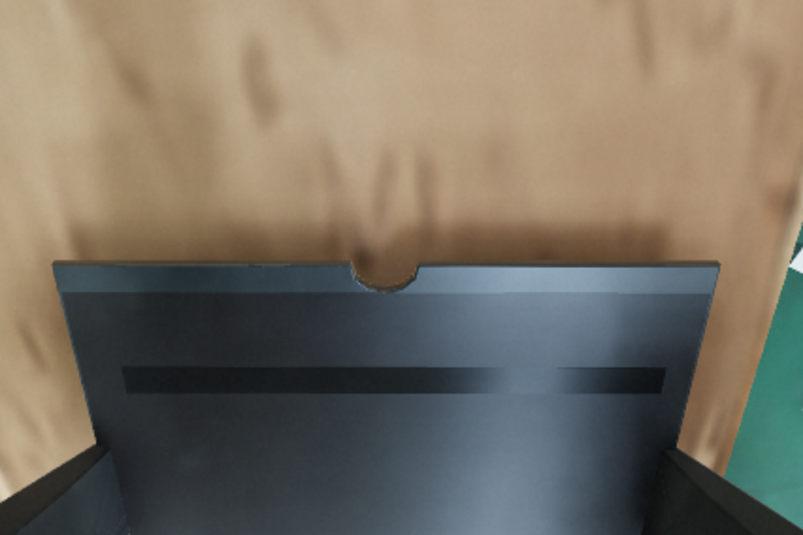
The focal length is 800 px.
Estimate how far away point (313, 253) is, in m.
0.110
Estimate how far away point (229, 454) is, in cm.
11.1
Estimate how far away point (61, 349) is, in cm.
11.9
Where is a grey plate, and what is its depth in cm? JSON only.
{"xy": [434, 515], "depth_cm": 11.7}
